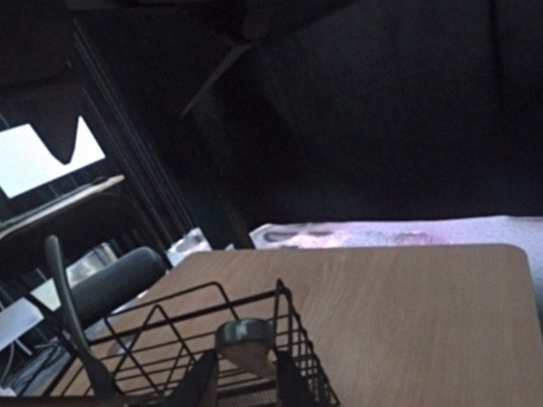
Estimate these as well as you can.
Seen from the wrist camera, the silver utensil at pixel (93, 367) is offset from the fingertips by 5.7 inches left.
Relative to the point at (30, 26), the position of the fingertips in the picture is lower.
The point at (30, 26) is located 5.0 inches from the end effector's fingertips.
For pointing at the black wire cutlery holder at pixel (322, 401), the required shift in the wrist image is down.
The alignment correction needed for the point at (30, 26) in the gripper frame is 2.6 inches left and 4.2 inches up.
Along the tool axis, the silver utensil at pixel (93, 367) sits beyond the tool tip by 4.6 inches.
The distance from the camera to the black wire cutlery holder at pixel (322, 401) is 9.0 inches.
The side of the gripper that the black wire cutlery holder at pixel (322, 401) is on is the right.
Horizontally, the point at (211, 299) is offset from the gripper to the left.
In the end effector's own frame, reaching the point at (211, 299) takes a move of 3.6 inches left, 8.8 inches down and 13.3 inches forward.
